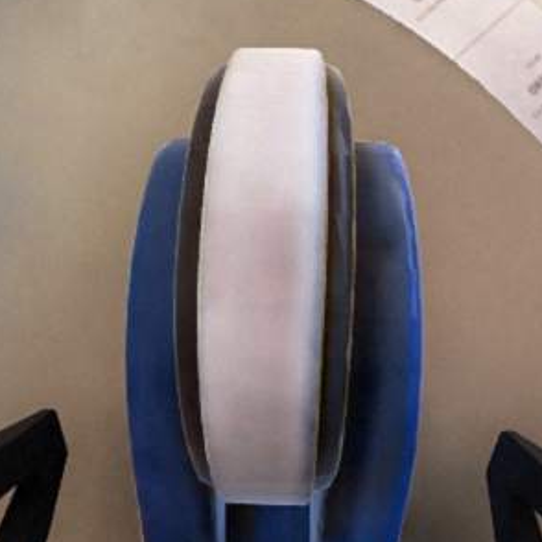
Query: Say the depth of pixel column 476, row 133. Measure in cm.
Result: 16.5
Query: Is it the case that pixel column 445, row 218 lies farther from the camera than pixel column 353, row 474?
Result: Yep.
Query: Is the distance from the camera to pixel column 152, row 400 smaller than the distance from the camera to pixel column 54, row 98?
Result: Yep.
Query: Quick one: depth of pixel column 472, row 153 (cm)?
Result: 16.4
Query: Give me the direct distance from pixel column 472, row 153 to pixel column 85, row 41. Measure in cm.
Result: 15.0
